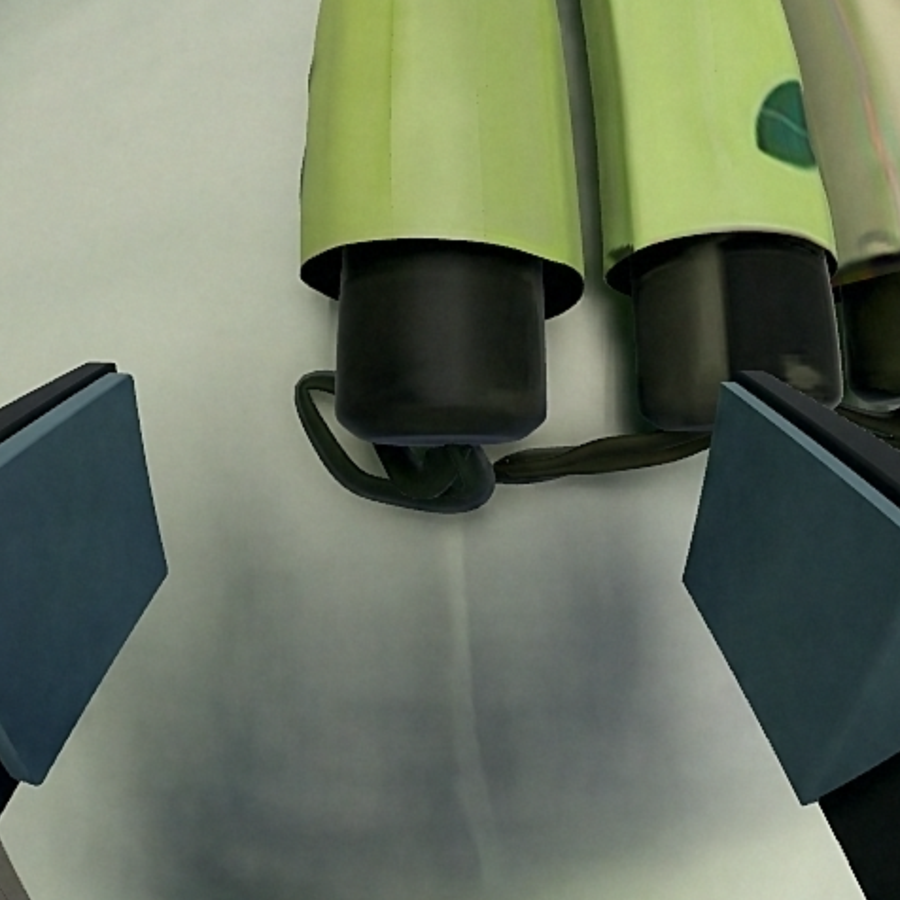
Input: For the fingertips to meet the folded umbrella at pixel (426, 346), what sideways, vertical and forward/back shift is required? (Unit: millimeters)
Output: 0 millimetres right / 10 millimetres up / 29 millimetres forward
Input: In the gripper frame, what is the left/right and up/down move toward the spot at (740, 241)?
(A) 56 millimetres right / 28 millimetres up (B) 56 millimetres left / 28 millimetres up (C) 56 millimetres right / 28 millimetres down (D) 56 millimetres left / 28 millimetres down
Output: (A)
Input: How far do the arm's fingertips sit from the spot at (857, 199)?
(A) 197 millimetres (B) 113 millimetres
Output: (B)
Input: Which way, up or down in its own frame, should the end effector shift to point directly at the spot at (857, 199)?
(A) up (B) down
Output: (A)
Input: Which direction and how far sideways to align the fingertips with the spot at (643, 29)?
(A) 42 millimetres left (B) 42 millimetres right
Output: (B)
